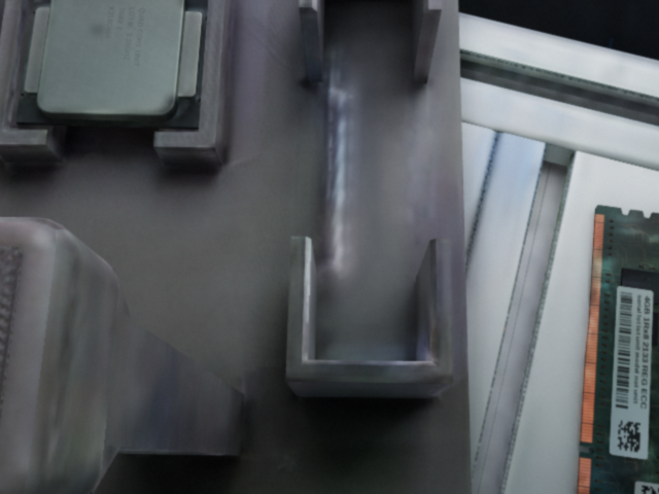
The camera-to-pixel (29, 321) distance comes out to 3 in.
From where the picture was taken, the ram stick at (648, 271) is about 9 in away.
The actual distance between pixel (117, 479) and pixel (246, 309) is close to 2 in.
